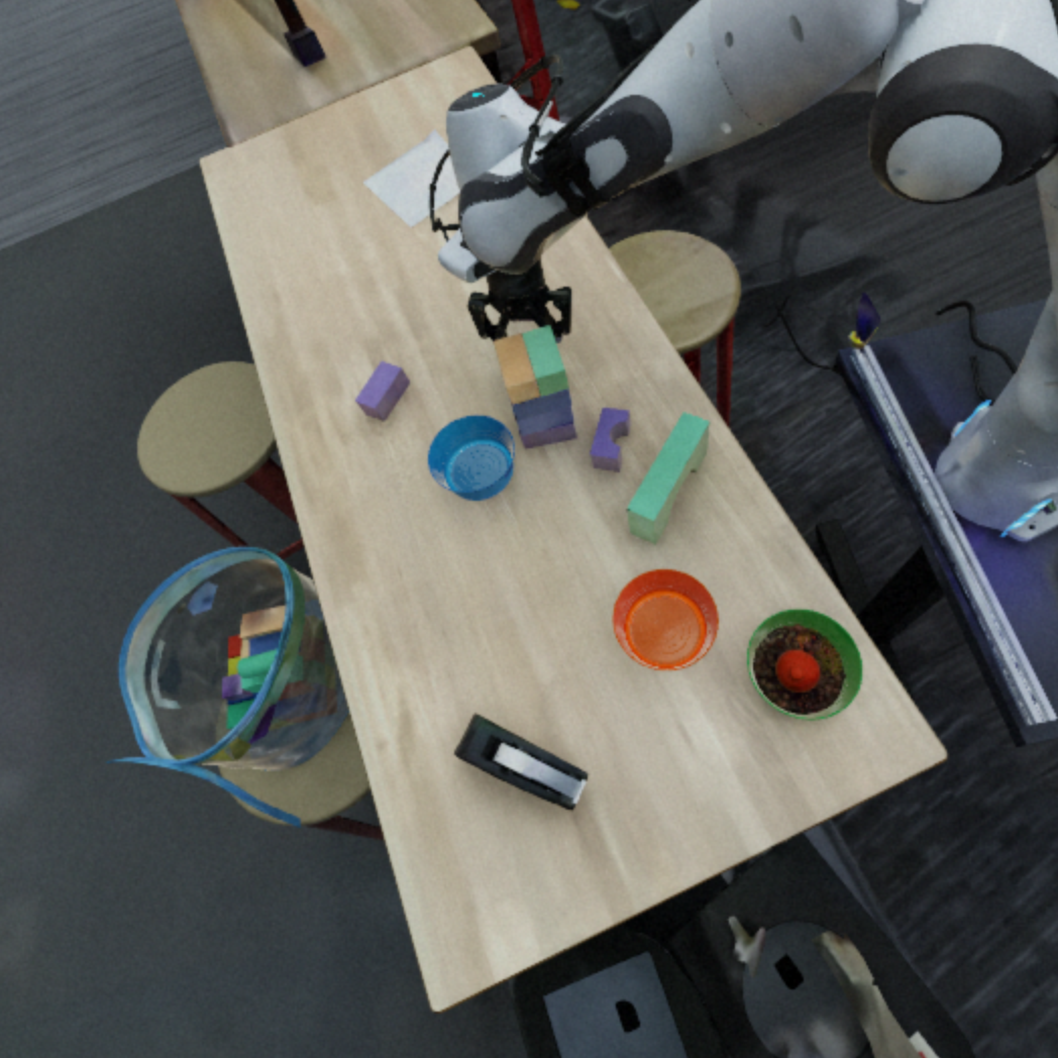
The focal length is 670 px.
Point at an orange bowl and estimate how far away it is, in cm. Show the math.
Pixel: (677, 632)
Opposite edges: (611, 619), (718, 619)
Size in pixels = 718 − 611 = 107 px
Actual size ≈ 12.2 cm
Distance = focal length × actual size ÷ size in pixels = 670 × 12.2 ÷ 107 = 76.4 cm
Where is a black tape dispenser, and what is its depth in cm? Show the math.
Pixel: (566, 778)
Opposite edges: (464, 733), (579, 795)
Size in pixels = √((579 − 464)² + (795 − 733)²) = 131 px
Actual size ≈ 14.1 cm
Distance = focal length × actual size ÷ size in pixels = 670 × 14.1 ÷ 131 = 72.1 cm
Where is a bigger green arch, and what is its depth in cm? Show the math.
Pixel: (685, 439)
Opposite edges: (636, 535), (701, 418)
Size in pixels = √((701 − 636)² + (535 − 418)²) = 134 px
Actual size ≈ 16.8 cm
Distance = focal length × actual size ÷ size in pixels = 670 × 16.8 ÷ 134 = 84.0 cm
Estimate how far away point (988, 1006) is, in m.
1.379
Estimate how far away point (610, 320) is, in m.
1.023
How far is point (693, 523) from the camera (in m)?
0.863
